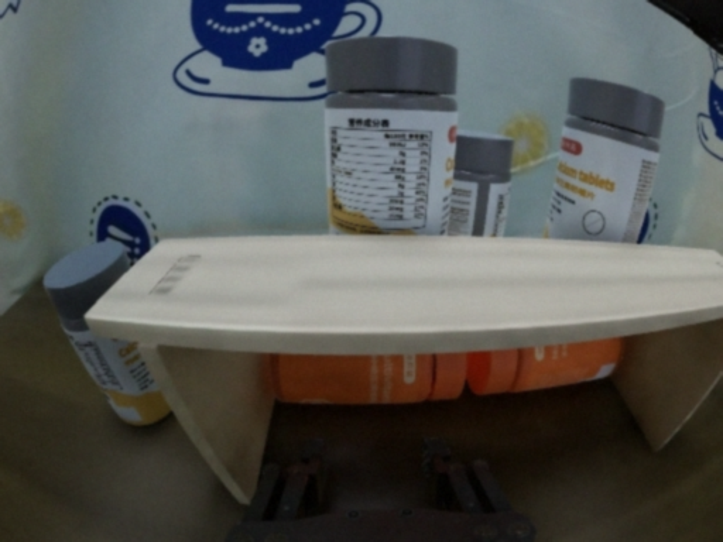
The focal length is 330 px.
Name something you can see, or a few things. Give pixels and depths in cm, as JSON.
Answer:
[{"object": "wooden tiered shelf", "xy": [187, 298], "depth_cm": 8.1}]

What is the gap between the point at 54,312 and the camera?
253mm

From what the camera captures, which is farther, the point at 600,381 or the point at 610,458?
the point at 600,381

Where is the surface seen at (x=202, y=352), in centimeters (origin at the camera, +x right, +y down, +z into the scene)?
(-5.4, 2.8, 10.1)

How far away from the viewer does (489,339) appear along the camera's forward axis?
0.072 m

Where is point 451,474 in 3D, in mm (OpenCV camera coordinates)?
(34, 78, 105)

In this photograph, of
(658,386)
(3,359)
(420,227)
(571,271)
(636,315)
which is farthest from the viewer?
(3,359)

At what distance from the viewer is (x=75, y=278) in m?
0.113

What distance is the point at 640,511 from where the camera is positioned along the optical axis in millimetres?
101

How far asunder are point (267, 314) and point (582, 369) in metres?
0.193

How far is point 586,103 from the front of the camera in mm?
107

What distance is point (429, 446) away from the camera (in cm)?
12.8

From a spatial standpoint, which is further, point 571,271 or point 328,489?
point 328,489

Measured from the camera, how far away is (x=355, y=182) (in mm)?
113

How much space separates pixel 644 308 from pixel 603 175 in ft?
0.222

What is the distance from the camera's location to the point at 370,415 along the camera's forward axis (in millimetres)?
185

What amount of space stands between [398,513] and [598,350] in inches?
6.45

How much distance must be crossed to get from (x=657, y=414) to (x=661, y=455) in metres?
0.031
